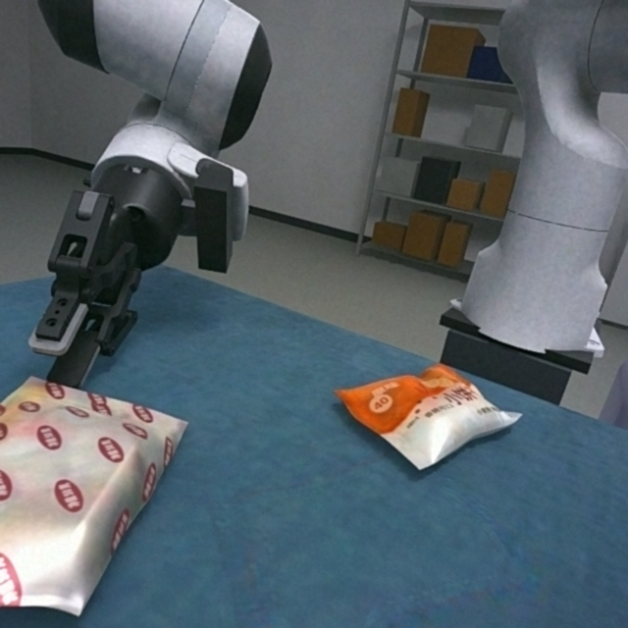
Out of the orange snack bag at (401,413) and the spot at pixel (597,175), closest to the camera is the orange snack bag at (401,413).
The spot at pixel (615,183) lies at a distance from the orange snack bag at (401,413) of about 14.4 in.
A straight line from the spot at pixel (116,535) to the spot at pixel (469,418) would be 9.7 in long.
